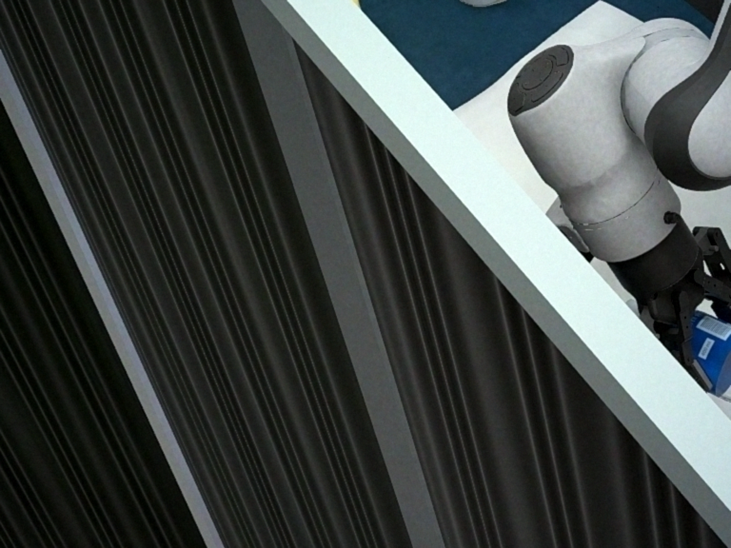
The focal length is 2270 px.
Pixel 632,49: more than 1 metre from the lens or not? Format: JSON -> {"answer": true}
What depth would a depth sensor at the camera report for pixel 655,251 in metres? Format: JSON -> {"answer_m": 1.91}
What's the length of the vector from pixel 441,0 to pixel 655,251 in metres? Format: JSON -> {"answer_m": 0.74}
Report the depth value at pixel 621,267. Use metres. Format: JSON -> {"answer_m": 1.93}
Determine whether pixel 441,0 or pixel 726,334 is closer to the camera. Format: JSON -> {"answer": "pixel 726,334"}
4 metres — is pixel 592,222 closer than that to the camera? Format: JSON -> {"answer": true}
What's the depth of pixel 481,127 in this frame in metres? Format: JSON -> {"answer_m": 2.43}
